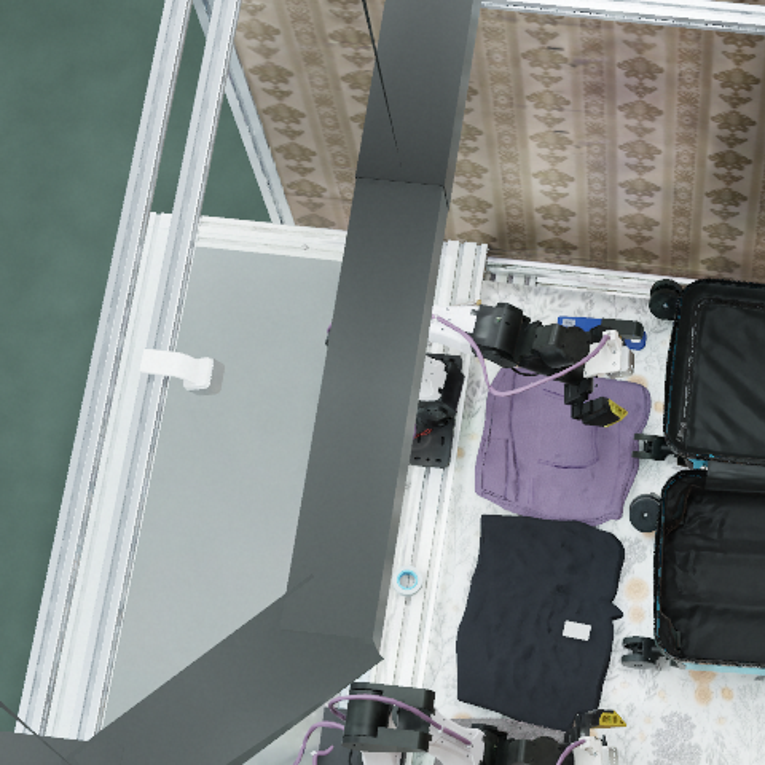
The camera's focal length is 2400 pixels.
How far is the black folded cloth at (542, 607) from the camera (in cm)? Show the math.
Real size ≈ 34.2 cm
Edge pixels: (519, 721), (561, 519)
Apparent size = √((561 - 519)² + (721 - 519)²) = 206 px
Distance = focal length · real size / apparent size = 2400 · 34.2 / 206 = 398.4 cm
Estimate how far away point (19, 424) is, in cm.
488.5
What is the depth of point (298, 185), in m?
4.023
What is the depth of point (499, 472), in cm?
400.5
